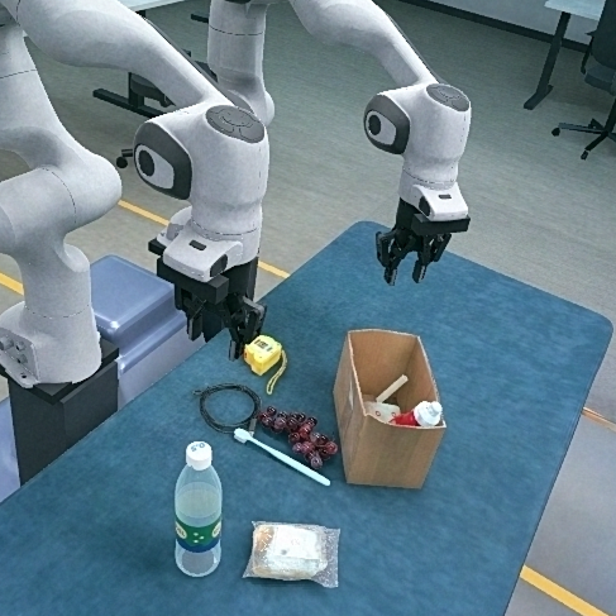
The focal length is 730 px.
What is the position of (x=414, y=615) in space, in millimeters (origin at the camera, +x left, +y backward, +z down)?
(-154, -1065, 445)

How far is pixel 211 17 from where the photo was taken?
1393mm

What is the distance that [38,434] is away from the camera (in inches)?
55.04

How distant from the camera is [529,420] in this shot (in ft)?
4.729

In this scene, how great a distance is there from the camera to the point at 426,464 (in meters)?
1.219

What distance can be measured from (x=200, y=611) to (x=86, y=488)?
0.911 feet

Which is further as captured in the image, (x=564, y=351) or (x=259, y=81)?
(x=564, y=351)

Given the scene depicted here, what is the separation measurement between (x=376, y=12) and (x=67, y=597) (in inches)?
39.89

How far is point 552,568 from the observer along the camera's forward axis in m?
2.083

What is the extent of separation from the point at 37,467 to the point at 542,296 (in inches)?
48.37

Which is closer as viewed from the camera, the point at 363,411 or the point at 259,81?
the point at 363,411

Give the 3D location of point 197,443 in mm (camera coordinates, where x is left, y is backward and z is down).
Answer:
(145, -970, 179)

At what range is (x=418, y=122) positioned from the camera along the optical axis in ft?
3.609

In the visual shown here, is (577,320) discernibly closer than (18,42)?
No

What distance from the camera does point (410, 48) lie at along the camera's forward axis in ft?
4.023

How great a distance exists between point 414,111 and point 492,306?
30.05 inches

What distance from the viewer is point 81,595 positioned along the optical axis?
101.9 cm
